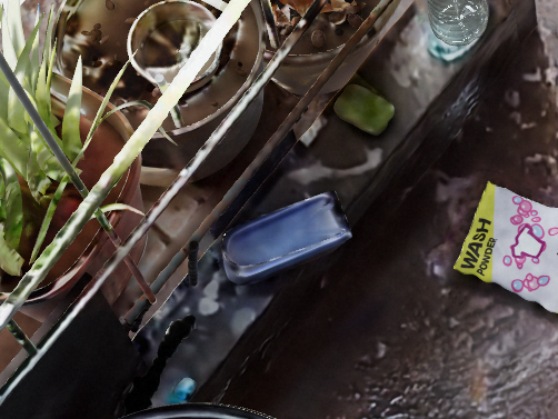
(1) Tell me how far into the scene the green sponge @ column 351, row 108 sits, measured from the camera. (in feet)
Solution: 8.4
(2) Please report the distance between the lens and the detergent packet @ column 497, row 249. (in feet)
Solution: 8.5
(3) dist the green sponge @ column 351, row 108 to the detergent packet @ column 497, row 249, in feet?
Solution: 0.7
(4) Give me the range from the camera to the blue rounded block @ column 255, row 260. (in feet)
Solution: 8.2
